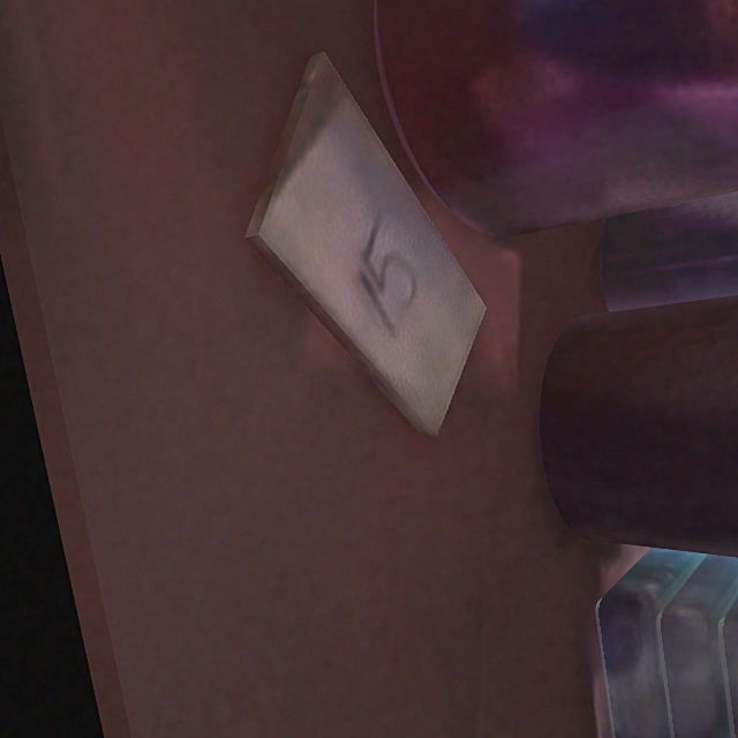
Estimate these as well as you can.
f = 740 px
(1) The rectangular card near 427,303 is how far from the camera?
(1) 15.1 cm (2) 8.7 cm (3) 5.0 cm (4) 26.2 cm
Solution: 4
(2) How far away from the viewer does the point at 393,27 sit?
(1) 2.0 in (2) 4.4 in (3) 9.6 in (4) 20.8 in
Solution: 3
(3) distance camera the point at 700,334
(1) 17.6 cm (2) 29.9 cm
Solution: 2
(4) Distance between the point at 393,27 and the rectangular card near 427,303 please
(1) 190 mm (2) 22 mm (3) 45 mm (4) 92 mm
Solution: 4
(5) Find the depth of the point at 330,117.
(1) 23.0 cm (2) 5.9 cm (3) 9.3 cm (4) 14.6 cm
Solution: 1
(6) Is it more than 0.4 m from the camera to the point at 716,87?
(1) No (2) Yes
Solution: 1
